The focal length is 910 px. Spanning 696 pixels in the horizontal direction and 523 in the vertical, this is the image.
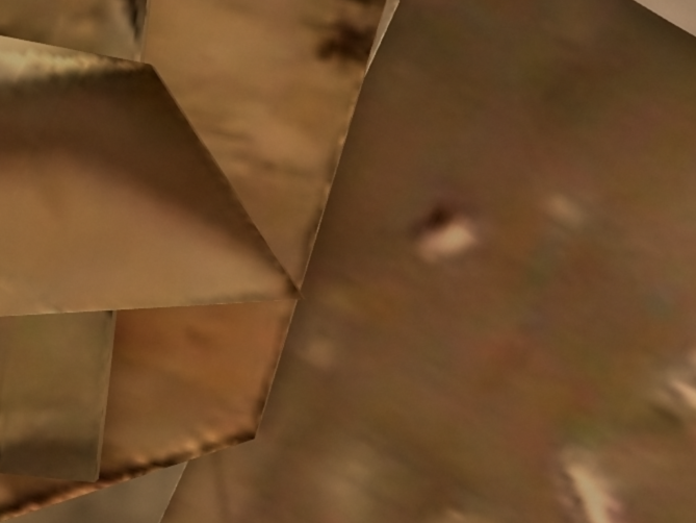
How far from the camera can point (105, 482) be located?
175 mm

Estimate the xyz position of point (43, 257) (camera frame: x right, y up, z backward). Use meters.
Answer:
(-0.050, 0.001, -0.148)

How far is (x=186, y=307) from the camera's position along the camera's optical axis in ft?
0.561

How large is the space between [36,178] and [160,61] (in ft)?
0.114

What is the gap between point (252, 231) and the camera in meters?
0.145

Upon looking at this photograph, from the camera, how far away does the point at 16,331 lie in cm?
17.1

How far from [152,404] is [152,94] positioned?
0.201ft

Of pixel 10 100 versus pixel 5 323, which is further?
pixel 5 323

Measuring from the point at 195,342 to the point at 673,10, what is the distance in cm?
10.4

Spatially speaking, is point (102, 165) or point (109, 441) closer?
point (102, 165)

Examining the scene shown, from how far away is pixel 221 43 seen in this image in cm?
16.6

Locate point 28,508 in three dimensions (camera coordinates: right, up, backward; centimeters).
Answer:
(-6.2, -4.8, -17.7)

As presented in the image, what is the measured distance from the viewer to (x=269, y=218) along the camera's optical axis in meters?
0.168

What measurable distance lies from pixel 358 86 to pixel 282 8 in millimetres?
20

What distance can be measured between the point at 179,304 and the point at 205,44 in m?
0.050

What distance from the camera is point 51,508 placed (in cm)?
18.0

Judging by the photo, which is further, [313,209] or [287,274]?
[313,209]

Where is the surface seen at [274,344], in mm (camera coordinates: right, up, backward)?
(-14, -15, -170)

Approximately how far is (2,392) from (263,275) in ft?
0.206

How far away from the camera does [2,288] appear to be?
149 millimetres

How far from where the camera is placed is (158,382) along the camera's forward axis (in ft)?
0.567
